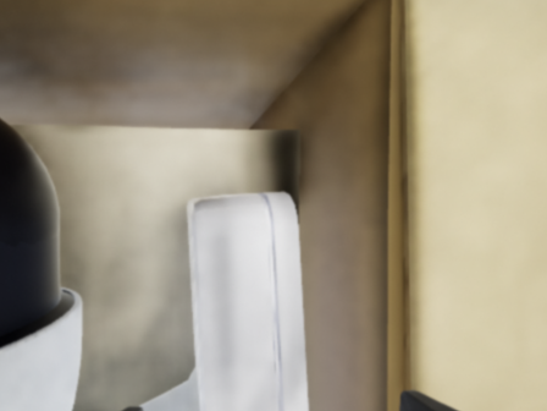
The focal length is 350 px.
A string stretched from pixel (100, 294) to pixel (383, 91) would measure 15.9 cm.
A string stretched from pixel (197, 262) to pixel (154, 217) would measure 9.5 cm.
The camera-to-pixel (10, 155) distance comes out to 11.0 cm.
